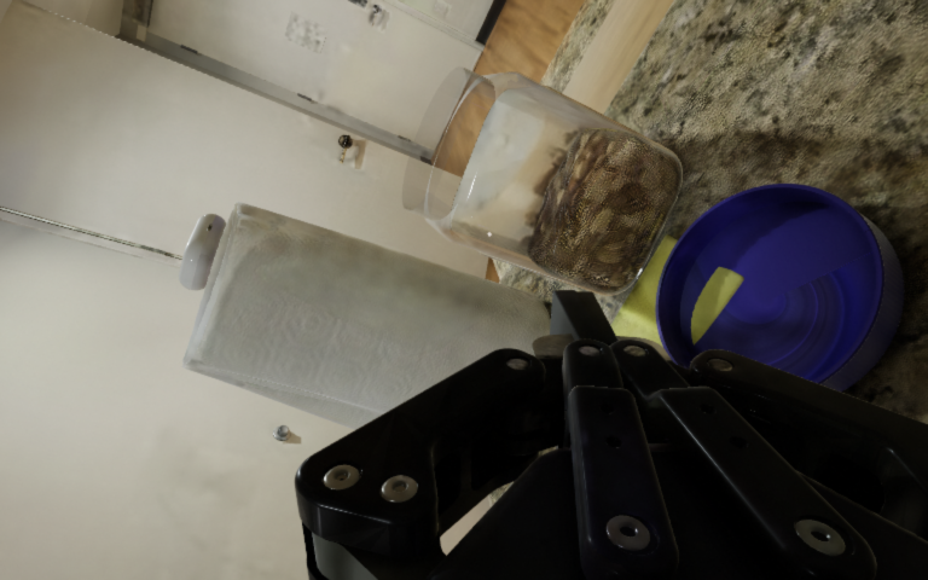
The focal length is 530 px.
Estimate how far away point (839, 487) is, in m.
0.11
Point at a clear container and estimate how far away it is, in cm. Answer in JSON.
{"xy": [476, 133], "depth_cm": 32.6}
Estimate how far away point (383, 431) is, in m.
0.10
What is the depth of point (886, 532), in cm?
7.8
